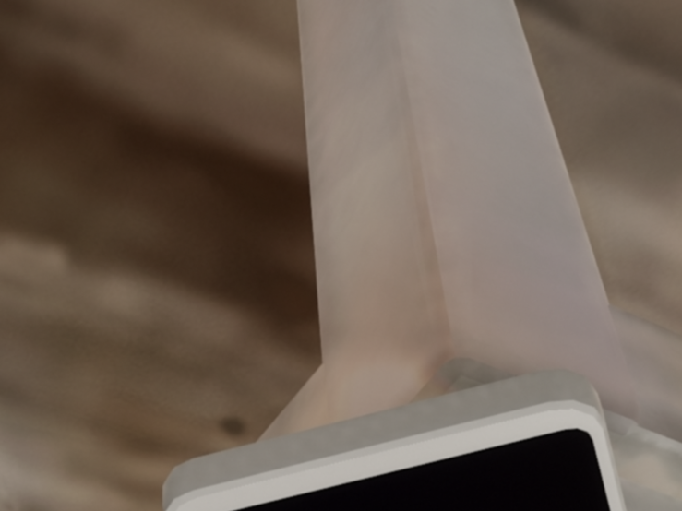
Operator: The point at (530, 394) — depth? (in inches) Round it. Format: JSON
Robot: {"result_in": 8}
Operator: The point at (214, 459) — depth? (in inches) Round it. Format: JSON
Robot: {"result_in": 9}
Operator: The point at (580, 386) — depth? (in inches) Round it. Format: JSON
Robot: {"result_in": 8}
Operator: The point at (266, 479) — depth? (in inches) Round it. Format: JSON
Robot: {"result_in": 9}
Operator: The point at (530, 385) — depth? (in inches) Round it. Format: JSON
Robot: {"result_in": 8}
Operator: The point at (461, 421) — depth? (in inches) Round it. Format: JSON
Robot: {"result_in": 8}
